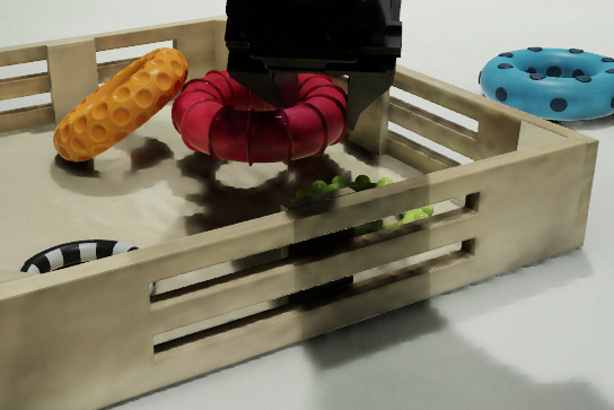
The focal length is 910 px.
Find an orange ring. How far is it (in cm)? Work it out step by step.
Location: (111, 101)
Edges: (59, 153), (183, 57)
Apparent size = √((183 - 59)² + (153 - 57)²) = 157 px
True size ≈ 8.6 cm
Depth = focal length · true size / apparent size = 910 · 8.6 / 157 = 49.8 cm
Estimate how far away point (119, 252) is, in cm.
40.2
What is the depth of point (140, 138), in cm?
55.3
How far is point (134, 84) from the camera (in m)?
0.476
